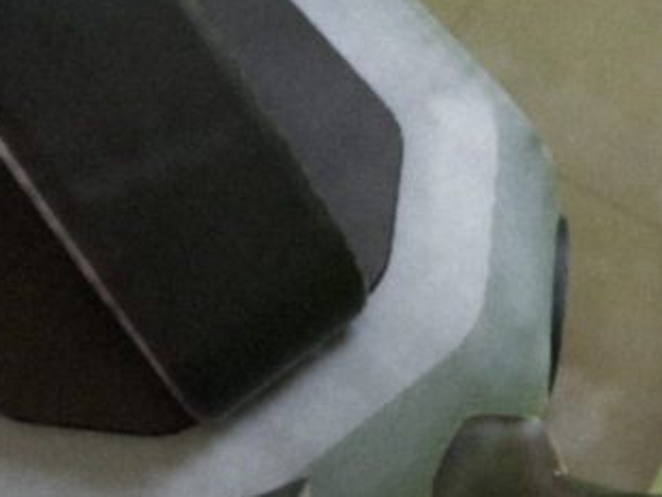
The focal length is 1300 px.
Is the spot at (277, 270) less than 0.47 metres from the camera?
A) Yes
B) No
B
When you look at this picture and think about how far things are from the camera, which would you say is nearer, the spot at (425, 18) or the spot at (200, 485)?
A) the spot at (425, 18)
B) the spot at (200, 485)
B
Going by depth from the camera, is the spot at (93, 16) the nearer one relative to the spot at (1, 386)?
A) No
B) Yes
B
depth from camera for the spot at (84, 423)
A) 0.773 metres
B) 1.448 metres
A
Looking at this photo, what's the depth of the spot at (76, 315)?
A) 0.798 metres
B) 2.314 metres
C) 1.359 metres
A
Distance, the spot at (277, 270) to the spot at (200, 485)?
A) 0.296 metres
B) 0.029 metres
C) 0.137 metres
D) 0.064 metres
C
